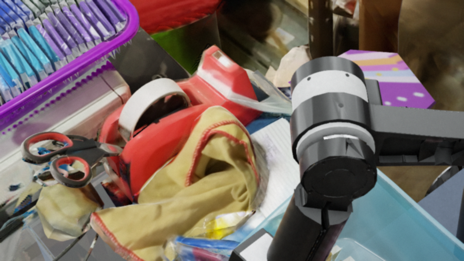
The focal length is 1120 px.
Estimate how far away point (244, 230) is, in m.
1.331
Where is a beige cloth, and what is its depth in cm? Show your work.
Location: (217, 196)
Edges: (124, 258), (252, 141)
Apparent size = √((252 − 124)² + (258 − 141)²) = 173 px
Real size ≈ 20.4 cm
Depth = focal length × real size / apparent size = 1120 × 20.4 / 173 = 132.1 cm
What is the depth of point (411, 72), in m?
1.688
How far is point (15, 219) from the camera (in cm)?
136.9
